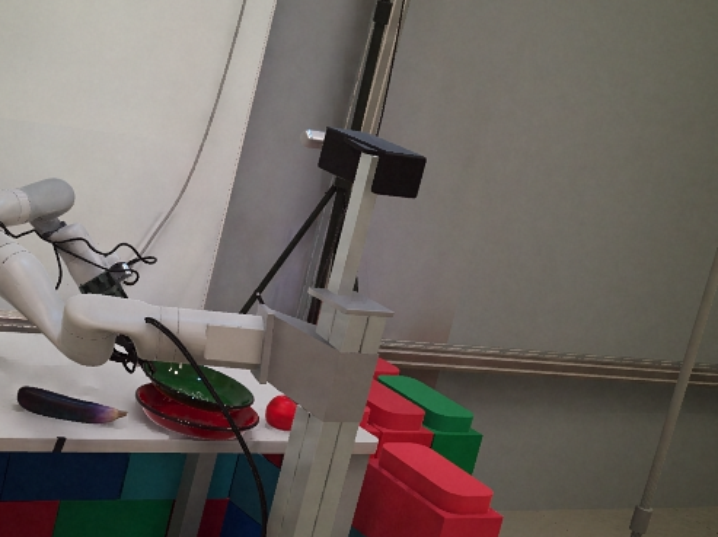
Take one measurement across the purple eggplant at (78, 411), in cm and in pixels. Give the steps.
Physical size ~ 18.8 cm
Edges: (17, 396), (115, 420)
Size in pixels = sqrt((115 - 17)**2 + (420 - 396)**2) = 101 px
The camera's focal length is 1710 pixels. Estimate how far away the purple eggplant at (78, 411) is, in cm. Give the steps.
Depth = focal length * physical size / size in pixels = 1710 * 18.8 / 101 = 318.3 cm
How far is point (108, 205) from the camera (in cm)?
393.9
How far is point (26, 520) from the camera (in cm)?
382.6
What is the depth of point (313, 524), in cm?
283.7
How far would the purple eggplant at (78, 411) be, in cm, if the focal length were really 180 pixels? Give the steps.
Depth = focal length * physical size / size in pixels = 180 * 18.8 / 101 = 33.5 cm
